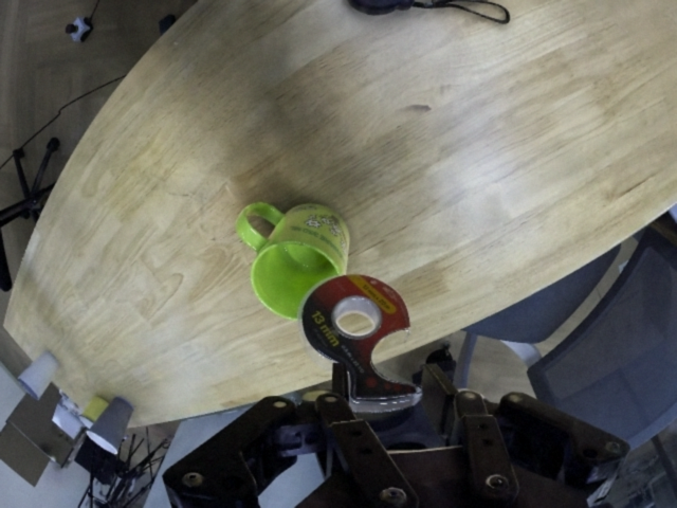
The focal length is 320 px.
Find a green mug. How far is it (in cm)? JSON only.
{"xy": [309, 236], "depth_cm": 27.0}
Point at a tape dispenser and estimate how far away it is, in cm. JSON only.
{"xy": [334, 345], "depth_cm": 16.8}
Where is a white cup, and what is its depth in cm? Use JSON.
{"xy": [38, 383], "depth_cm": 51.9}
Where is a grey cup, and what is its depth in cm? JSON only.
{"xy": [117, 421], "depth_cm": 56.5}
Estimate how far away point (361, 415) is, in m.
1.619
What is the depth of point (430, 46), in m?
0.251
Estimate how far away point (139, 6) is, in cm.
73.1
